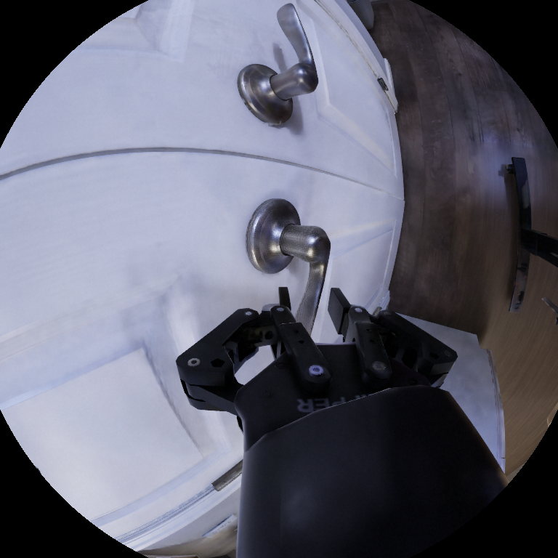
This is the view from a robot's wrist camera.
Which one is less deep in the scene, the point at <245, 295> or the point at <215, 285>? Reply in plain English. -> That would be the point at <215, 285>.
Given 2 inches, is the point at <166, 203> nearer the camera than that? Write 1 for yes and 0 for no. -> 0
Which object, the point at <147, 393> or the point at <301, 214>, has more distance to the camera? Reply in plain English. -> The point at <301, 214> is the more distant one.
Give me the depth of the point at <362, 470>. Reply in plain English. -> Roughly 0.9 inches from the viewpoint.
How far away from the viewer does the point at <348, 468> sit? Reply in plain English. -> Roughly 1.0 inches from the viewpoint.
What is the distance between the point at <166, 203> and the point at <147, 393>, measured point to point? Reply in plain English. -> Around 5.4 inches, point to point.
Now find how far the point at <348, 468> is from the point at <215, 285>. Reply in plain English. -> Somewhere around 5.6 inches.
